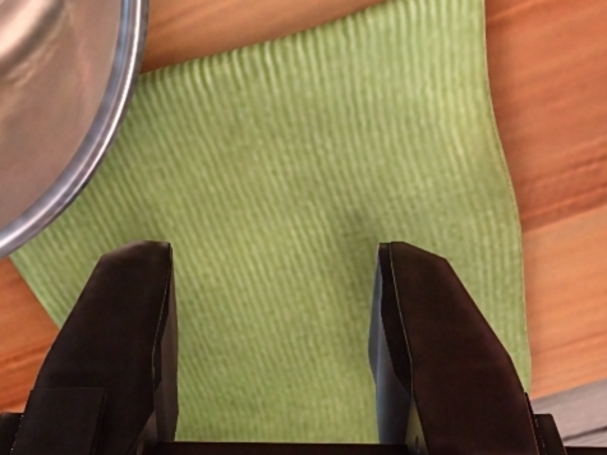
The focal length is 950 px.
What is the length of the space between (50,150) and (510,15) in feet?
0.277

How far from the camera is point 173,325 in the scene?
15.4 cm

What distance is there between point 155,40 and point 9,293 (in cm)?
7.2

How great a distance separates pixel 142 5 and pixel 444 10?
6.2cm

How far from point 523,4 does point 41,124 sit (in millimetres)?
87

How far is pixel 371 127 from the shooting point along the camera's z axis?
0.178 meters

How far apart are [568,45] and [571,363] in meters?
0.081

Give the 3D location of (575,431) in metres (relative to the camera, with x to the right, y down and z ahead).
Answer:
(0.061, 0.046, 0.216)

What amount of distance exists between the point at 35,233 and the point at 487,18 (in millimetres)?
88

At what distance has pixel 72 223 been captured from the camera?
0.191 meters

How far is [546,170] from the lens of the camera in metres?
0.191

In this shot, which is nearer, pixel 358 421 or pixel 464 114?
pixel 464 114

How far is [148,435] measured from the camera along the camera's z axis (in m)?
0.127

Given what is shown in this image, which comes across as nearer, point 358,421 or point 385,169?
point 385,169

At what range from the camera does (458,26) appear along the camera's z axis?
0.546 feet

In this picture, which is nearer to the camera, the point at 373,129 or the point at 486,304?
the point at 373,129

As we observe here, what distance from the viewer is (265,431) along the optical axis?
0.221 metres

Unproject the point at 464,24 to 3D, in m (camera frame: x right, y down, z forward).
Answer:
(0.028, -0.035, 0.166)

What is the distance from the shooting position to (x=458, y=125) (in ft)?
0.583

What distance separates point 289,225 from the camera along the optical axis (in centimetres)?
19.1

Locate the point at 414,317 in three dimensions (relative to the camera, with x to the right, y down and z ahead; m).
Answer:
(0.016, 0.013, 0.140)
